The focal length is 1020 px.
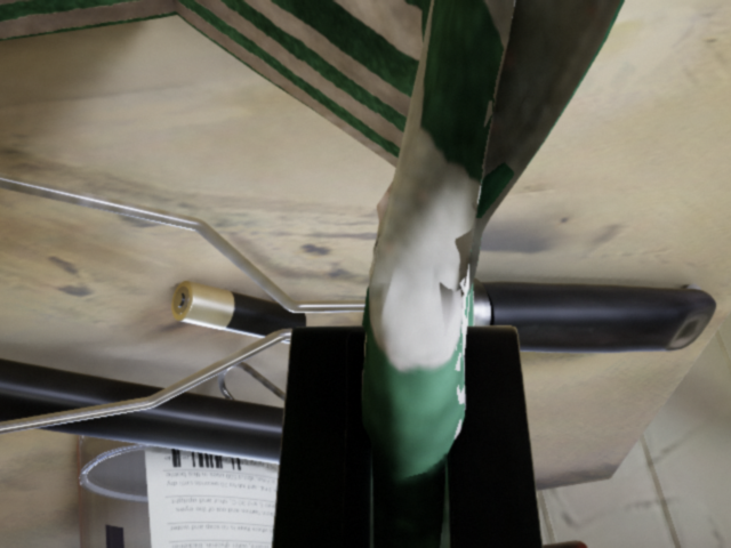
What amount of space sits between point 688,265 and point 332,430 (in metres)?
0.360

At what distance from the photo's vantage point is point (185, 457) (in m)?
0.410

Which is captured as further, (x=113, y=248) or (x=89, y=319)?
(x=89, y=319)

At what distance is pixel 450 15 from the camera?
0.068m

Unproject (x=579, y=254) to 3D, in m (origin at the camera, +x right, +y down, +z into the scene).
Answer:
(0.082, -0.008, 0.391)

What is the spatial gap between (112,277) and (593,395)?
27.0 cm

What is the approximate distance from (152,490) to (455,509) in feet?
1.122

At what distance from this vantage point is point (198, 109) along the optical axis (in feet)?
0.934

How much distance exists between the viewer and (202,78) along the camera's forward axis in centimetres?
27.5

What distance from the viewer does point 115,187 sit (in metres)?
0.308

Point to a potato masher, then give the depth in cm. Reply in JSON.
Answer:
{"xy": [584, 330], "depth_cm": 39.0}

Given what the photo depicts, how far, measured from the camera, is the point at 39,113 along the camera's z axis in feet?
0.904

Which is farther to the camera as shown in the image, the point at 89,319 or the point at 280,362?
the point at 280,362

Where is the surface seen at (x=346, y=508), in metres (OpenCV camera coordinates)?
(-0.001, 0.017, 0.076)

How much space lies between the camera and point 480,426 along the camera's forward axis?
81 mm

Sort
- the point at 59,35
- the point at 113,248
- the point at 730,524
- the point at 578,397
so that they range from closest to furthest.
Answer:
the point at 59,35
the point at 113,248
the point at 578,397
the point at 730,524

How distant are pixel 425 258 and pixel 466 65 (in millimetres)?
16

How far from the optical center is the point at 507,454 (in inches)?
3.11
